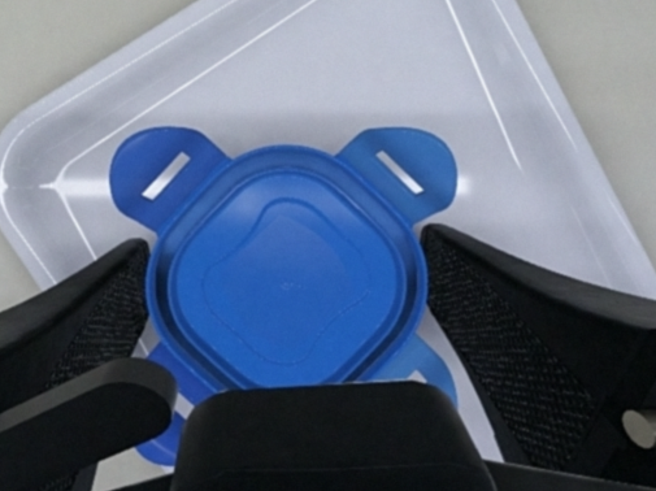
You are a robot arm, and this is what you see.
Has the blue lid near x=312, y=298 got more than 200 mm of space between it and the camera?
No
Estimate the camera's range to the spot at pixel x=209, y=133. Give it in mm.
~128 mm
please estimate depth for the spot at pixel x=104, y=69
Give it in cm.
~10.9 cm
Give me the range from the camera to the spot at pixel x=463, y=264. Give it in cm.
~10.2 cm
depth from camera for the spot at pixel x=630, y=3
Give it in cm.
~14.7 cm
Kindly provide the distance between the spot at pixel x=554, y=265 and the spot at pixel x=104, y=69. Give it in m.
~0.181 m
